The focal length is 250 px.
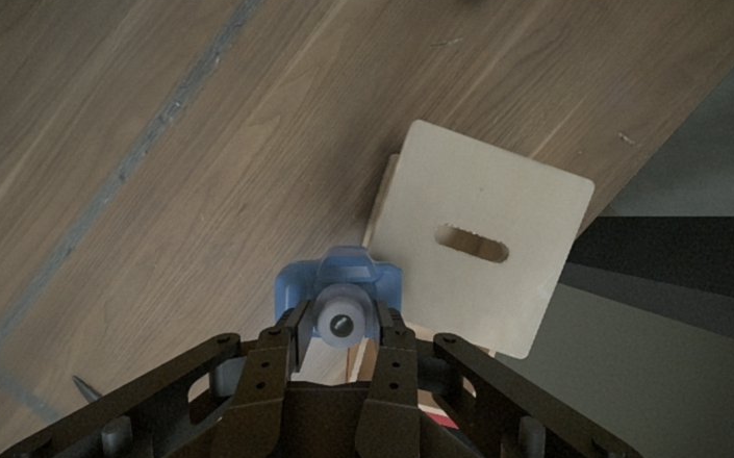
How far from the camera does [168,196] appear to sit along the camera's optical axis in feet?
0.942

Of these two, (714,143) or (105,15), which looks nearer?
(105,15)

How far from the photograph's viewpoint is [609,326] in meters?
1.269

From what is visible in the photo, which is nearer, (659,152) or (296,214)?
(296,214)

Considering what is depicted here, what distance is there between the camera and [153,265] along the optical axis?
0.290 metres

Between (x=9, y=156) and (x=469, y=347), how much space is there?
0.509 m

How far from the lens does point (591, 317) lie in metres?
1.261

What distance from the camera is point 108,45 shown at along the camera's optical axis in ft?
0.904

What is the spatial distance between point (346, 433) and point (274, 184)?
27.9 centimetres

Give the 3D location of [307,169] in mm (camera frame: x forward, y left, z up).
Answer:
(296, 73, 71)

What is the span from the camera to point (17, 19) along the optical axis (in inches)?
10.55

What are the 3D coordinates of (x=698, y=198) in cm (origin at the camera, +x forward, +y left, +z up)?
(92.9, -113.2, 10.3)

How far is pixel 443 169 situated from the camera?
0.193 m

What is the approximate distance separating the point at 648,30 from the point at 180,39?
1.763 ft

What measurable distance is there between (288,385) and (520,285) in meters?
0.191

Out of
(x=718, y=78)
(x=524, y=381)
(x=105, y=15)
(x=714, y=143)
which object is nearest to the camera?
(x=524, y=381)

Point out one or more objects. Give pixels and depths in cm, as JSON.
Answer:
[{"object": "wooden box", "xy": [504, 213], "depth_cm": 19.8}]

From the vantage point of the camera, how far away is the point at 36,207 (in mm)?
278
